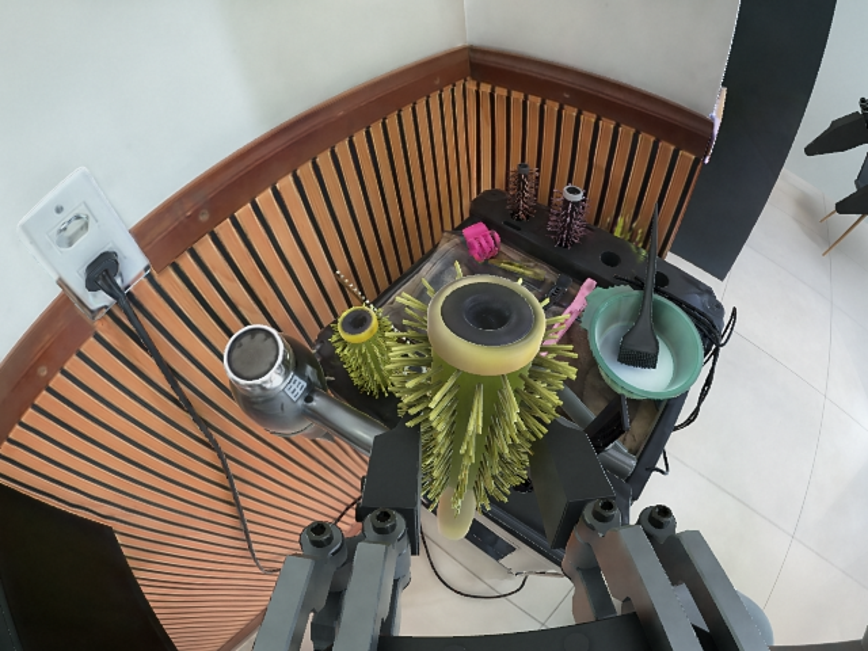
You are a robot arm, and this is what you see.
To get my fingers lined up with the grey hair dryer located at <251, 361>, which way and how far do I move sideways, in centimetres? 16 cm to the left
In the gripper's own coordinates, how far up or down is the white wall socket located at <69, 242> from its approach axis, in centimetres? 5 cm up
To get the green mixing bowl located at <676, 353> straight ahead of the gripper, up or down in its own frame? down
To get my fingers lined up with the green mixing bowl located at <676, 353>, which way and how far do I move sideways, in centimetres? 25 cm to the right
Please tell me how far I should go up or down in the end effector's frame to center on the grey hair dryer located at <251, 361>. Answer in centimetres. 6 cm down
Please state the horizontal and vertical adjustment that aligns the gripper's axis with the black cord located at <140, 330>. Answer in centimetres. 27 cm to the left, 3 cm down
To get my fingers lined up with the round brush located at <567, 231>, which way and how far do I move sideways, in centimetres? 15 cm to the right
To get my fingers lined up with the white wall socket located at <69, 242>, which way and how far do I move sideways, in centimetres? 30 cm to the left
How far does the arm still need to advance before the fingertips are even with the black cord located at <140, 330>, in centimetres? about 13 cm
